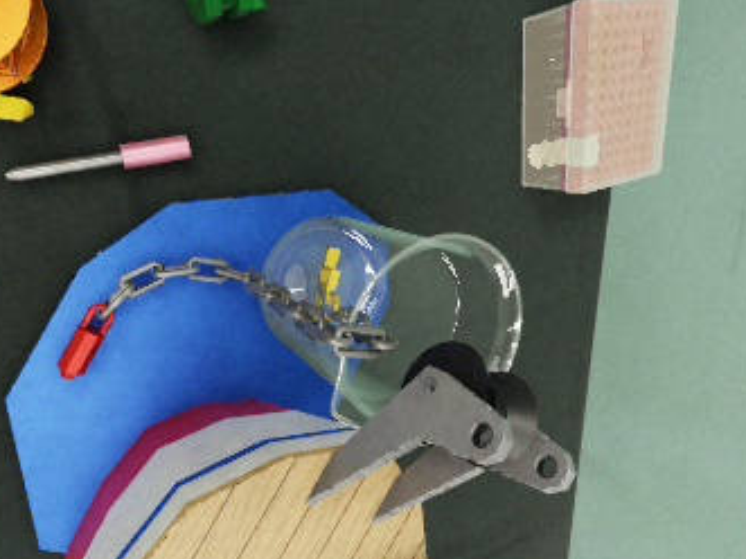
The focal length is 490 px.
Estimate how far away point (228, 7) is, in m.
0.24
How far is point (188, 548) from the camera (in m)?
0.18
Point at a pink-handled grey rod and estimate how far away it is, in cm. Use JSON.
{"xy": [134, 158], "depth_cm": 23.6}
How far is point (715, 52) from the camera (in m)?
0.56
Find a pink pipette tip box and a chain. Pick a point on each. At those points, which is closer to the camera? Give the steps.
Pink pipette tip box: pixel (609, 48), depth ≈ 30.0 cm
Chain: pixel (382, 343), depth ≈ 18.5 cm
Compare the depths: 18.5 < 30.0
Closer to the camera: chain
